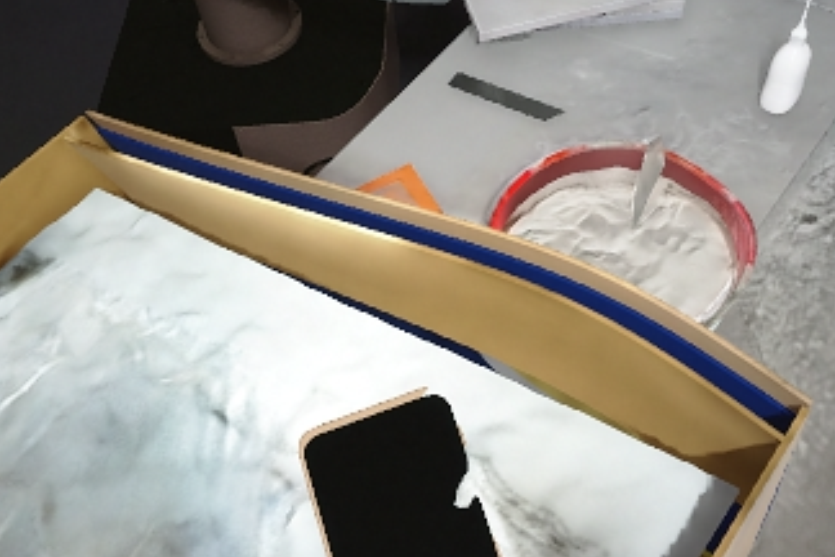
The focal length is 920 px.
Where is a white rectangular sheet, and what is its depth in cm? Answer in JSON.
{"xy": [114, 452], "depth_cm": 43.2}
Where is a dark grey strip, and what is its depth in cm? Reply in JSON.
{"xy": [478, 86], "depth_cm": 75.7}
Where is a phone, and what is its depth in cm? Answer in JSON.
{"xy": [364, 524], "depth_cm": 39.2}
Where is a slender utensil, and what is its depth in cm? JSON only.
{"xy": [653, 150], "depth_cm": 64.0}
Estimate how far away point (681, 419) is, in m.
0.41
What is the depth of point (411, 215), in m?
0.45
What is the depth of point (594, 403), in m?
0.46
